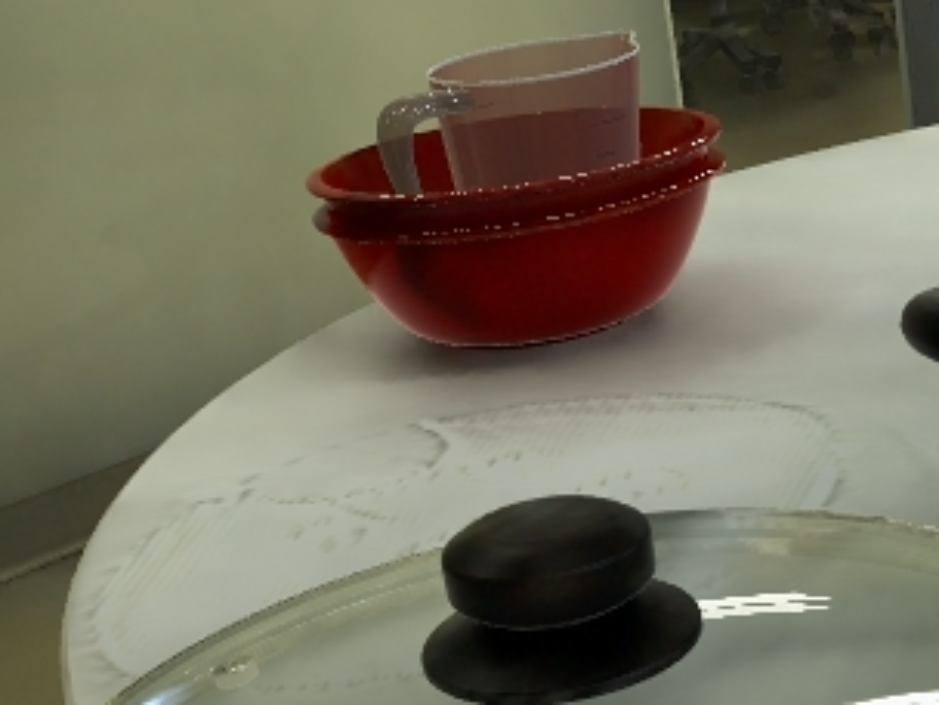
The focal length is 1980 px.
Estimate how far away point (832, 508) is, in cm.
55.7
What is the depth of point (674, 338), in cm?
74.3
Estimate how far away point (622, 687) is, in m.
0.395
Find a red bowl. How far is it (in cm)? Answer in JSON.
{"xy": [474, 289], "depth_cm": 72.6}
